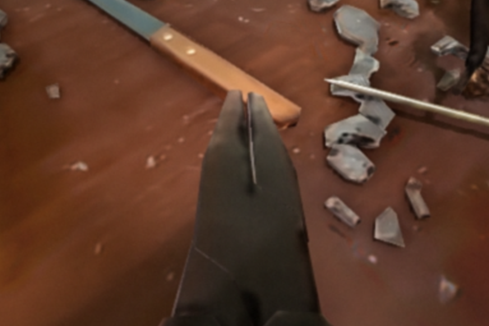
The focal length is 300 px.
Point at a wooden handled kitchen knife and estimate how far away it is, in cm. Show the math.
Pixel: (155, 30)
Opposite edges: (164, 57), (181, 31)
Span in pixels = √((181 − 164)² + (57 − 31)²) = 31 px
Real span ≈ 2.1 cm
Depth = focal length × real span ÷ span in pixels = 300 × 2.1 ÷ 31 = 20.3 cm
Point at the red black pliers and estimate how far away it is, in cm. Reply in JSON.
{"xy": [259, 216], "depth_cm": 7.9}
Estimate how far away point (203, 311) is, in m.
0.069
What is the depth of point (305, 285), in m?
0.072
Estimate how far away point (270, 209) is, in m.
0.080
